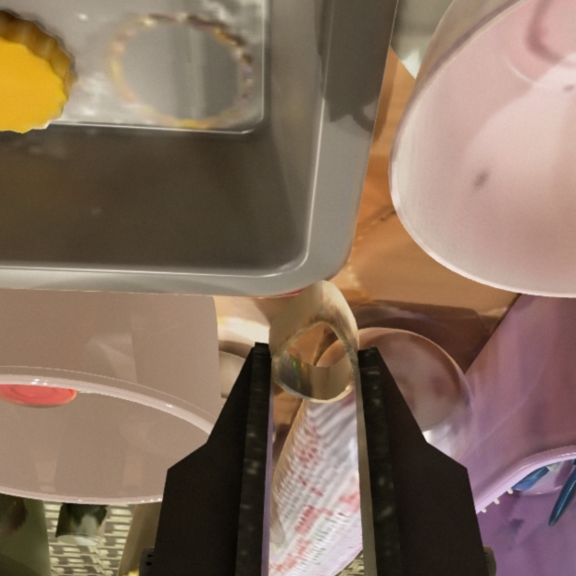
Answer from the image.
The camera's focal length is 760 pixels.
> I'm wondering how far the surface at <227, 282> is from the hollow ring at <308, 308>. (Unit: inches) Round it. Reply in plain English.
The actual distance between the hollow ring at <308, 308> and the surface at <227, 282> is close to 4 in.
> What's the distance from my viewpoint to the hollow ring at <308, 308> (inches)? Round it. Reply in plain English.
From the viewpoint of this photo, the hollow ring at <308, 308> is 5 in away.
> How far is the surface at <227, 282> from where the picture was taken (inches)? Round it. Reply in plain English.
Seen from the camera, the surface at <227, 282> lies at a depth of 9 in.
> Give me the depth of the surface at <431, 136>. (Unit: inches) Round it. Reply in plain English.
The z-distance from the camera to the surface at <431, 136> is 6 in.
> Distance of the surface at <14, 0> from the lens (inches)? Round it. Reply in plain English.
The depth of the surface at <14, 0> is 8 in.
